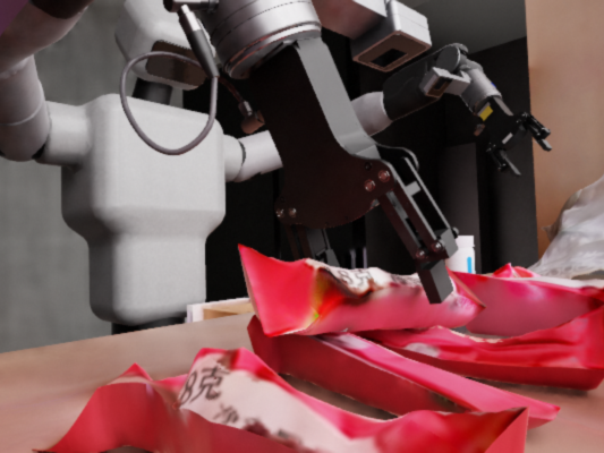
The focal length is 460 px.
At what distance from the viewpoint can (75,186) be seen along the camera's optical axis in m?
0.767

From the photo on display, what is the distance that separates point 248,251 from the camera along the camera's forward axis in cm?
22.9

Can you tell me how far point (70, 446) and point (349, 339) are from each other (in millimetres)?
127

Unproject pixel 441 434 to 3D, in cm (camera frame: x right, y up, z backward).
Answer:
(2.8, -4.2, -9.3)

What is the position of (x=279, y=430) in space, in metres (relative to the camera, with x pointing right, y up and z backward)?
(-0.006, -0.050, -0.114)

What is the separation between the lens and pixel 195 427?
13.7 cm

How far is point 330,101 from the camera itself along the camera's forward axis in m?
0.239

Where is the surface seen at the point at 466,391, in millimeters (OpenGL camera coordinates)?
(62, -63, -177)

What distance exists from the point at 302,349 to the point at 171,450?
0.097 m

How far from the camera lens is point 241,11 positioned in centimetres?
22.0

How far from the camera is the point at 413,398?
184mm

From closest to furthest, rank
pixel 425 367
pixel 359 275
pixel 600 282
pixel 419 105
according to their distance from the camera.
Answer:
pixel 425 367, pixel 359 275, pixel 600 282, pixel 419 105

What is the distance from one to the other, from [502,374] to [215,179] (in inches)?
27.38

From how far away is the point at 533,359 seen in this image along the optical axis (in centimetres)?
23.1

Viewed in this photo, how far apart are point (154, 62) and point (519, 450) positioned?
81.8 centimetres

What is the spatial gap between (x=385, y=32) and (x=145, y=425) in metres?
0.271

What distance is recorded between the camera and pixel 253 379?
13.8 centimetres

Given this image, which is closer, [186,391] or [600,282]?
[186,391]

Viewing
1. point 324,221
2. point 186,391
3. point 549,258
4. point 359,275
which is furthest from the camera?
point 549,258

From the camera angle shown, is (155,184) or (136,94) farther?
(136,94)

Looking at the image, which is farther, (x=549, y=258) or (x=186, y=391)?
(x=549, y=258)

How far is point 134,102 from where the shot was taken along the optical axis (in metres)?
0.758

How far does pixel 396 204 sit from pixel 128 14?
0.746 m
